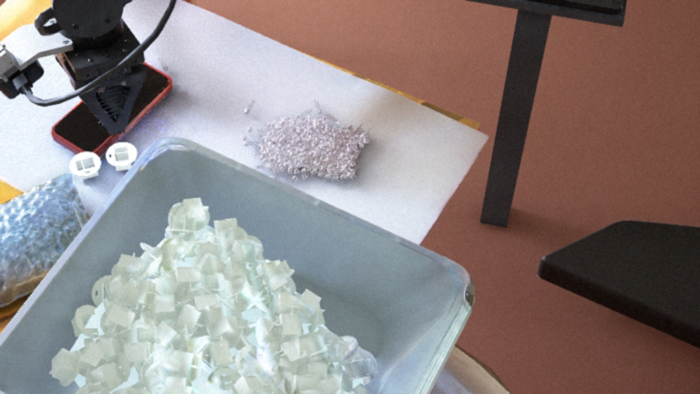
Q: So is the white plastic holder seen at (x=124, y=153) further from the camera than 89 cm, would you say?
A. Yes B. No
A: A
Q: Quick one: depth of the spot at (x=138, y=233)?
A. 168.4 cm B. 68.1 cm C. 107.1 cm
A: C
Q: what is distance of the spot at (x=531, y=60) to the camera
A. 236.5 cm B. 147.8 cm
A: B
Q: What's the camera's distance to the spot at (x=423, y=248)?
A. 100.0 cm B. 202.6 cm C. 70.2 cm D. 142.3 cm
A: A
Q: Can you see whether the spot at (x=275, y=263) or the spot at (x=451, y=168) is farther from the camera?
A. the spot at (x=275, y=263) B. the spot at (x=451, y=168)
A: B
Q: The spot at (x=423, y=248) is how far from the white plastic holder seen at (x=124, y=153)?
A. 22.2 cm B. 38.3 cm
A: B
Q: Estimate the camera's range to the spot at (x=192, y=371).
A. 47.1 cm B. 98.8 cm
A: B
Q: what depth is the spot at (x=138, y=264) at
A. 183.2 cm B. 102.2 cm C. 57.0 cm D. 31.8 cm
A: B
